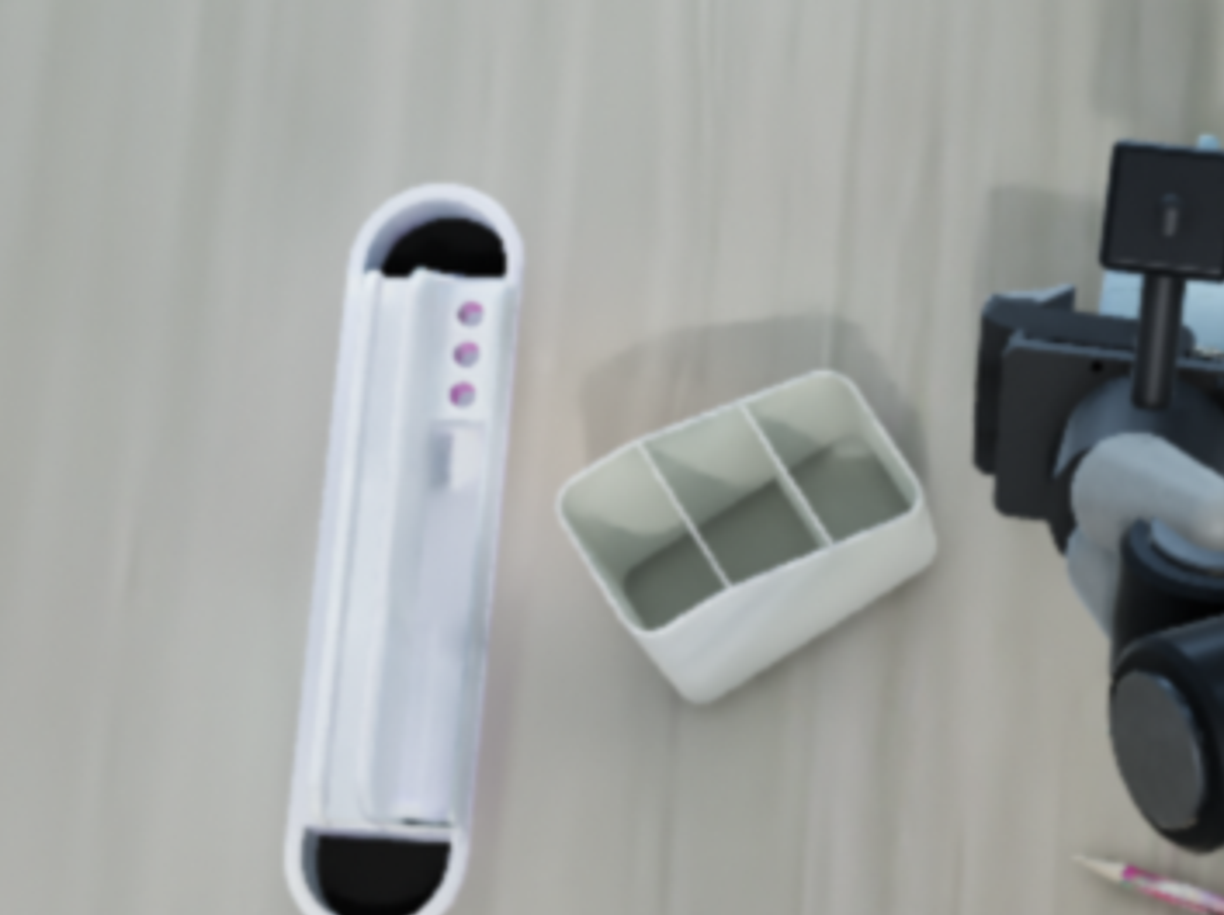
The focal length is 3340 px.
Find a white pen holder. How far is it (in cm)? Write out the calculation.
Location: (726, 500)
Opposite edges: (614, 607), (886, 435)
Apparent span = √((886 - 614)² + (607 - 435)²) = 322 px
True span ≈ 11.8 cm
Distance from the camera = focal length × true span / apparent span = 3340 × 11.8 / 322 = 122.4 cm
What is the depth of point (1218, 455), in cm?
106.9
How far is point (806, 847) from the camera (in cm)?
121.8
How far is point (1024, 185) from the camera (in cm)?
127.7
